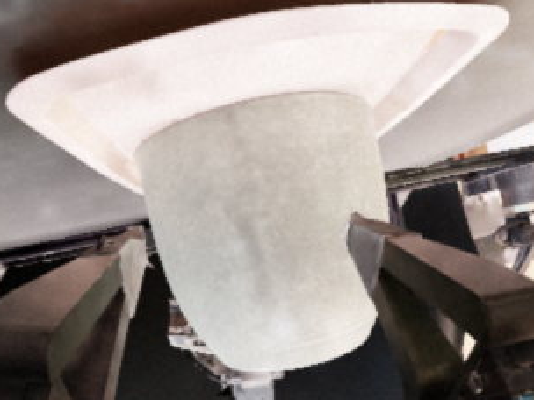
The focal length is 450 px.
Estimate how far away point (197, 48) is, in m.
0.097
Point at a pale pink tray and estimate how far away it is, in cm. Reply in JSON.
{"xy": [64, 99], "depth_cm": 12.9}
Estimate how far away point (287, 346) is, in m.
0.175
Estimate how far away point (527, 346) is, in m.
0.074
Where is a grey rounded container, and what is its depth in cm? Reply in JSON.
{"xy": [234, 185], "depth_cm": 16.7}
